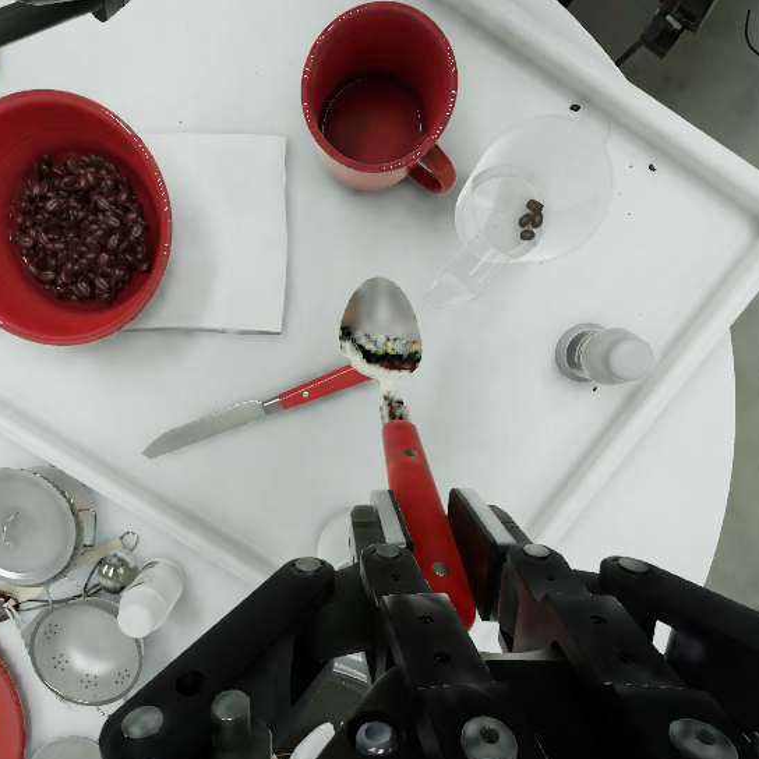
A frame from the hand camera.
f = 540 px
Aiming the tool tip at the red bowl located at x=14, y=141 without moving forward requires 23.7 centimetres to the left and 16.0 centimetres up.
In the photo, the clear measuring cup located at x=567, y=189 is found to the right of the gripper.
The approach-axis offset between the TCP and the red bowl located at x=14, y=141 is 26.2 centimetres.
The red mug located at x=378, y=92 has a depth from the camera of 38.8 centimetres.
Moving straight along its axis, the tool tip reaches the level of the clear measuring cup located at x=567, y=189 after 23.9 centimetres.
